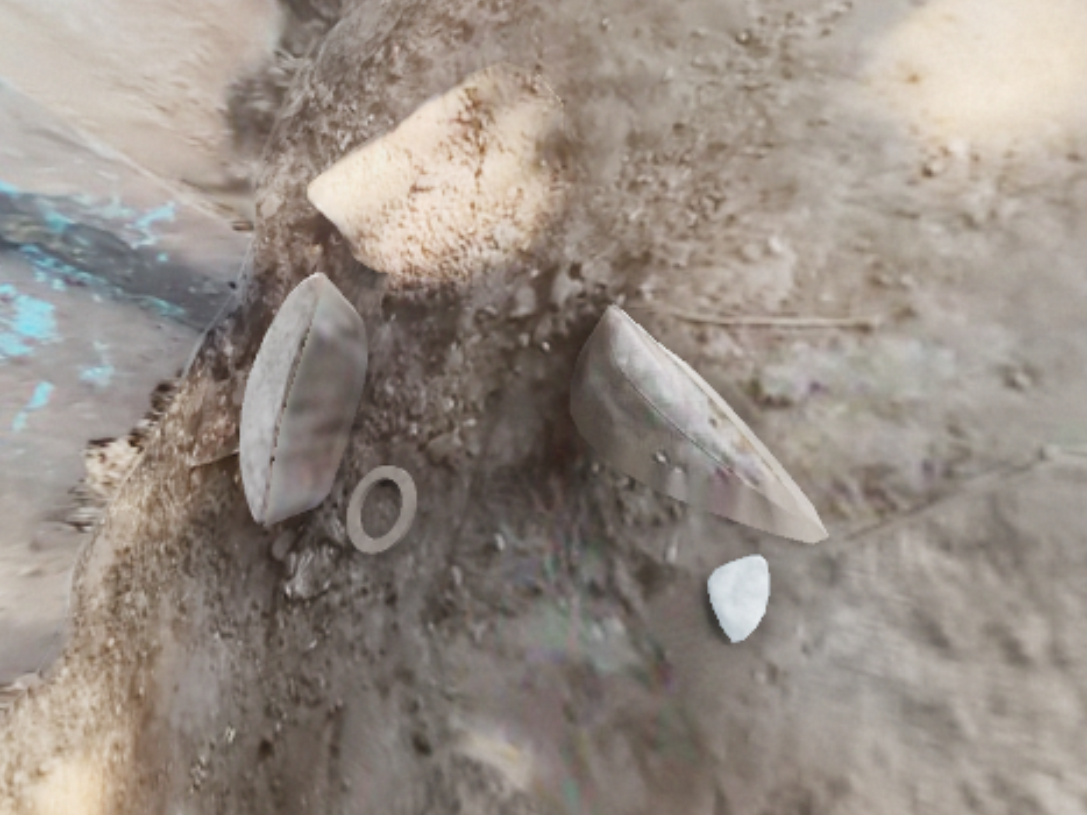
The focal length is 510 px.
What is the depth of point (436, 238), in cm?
22.5
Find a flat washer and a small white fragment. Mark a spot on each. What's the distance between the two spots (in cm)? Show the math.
Flat washer: at (406, 518), depth ≈ 18.7 cm
Small white fragment: at (729, 592), depth ≈ 12.9 cm
Gap in the image plane ≈ 9.9 cm
Depth gap = 18.7 − 12.9 = 5.8 cm
Straight-line distance = √(gap in the image plane² + depth gap²) = √(9.9² + 5.8²) = 11.5 cm
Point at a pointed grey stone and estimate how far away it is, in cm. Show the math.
Location: (718, 464)
Opposite edges: (579, 356), (800, 540)
Size in pixels = √((800 − 579)² + (540 − 356)²) = 288 px
Actual size ≈ 8.3 cm
Distance = focal length × actual size / size in pixels = 510 × 8.3 / 288 = 14.7 cm
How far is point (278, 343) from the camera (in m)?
0.204
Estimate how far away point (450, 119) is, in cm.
23.4
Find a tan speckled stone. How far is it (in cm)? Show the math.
Location: (464, 136)
Opposite edges: (353, 253), (561, 102)
Size in pixels = √((561 − 353)² + (253 − 102)²) = 257 px
Actual size ≈ 11.6 cm
Distance = focal length × actual size / size in pixels = 510 × 11.6 / 257 = 23.0 cm
